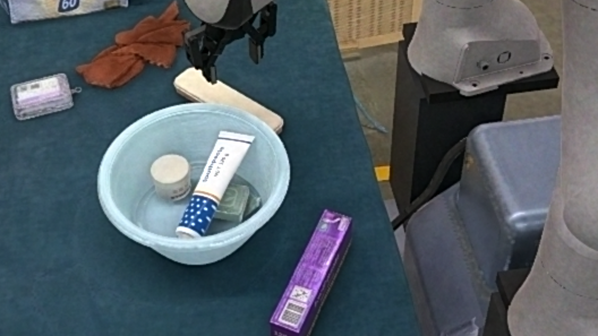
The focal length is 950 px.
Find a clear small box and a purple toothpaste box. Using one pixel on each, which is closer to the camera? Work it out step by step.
Clear small box: pixel (37, 103), depth: about 147.5 cm
Purple toothpaste box: pixel (291, 334), depth: about 113.3 cm
Depths: 113.3 < 147.5
Answer: purple toothpaste box
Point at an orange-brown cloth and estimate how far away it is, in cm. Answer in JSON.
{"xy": [127, 66], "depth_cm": 153.8}
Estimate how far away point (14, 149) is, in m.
1.440
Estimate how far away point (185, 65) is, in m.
1.557
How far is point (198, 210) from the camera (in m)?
1.268
